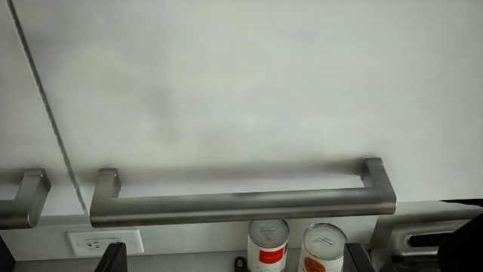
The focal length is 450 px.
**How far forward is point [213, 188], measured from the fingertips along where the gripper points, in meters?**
0.093 m

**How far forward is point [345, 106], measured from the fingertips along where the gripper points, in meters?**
0.070 m

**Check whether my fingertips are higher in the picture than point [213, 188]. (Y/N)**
N

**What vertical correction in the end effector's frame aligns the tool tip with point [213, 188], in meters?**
down by 0.012 m

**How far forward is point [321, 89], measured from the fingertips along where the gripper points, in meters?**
0.064 m

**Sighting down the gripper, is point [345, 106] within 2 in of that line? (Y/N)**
N

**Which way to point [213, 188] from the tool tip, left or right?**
left

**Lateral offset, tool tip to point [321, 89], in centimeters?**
right by 4.5 cm

